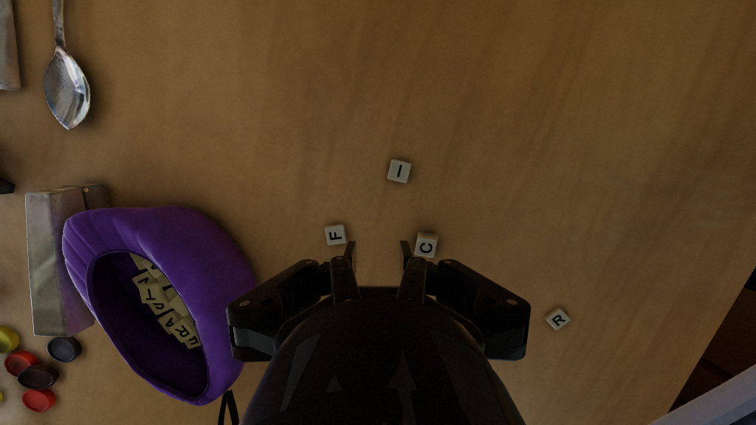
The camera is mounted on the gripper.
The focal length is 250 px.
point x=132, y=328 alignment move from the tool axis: Left: 22.8 cm and down: 7.8 cm.
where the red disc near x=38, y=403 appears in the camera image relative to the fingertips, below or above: Below.
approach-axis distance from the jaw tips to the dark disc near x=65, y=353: 3.5 cm.
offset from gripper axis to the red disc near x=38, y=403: Left: 38.3 cm and down: 19.4 cm.
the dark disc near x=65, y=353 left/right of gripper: Left.
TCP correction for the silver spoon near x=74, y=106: Left: 26.4 cm and up: 12.0 cm.
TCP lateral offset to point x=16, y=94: Left: 32.0 cm.
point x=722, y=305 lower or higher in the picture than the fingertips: Lower.
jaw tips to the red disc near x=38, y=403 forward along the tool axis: 3.5 cm.
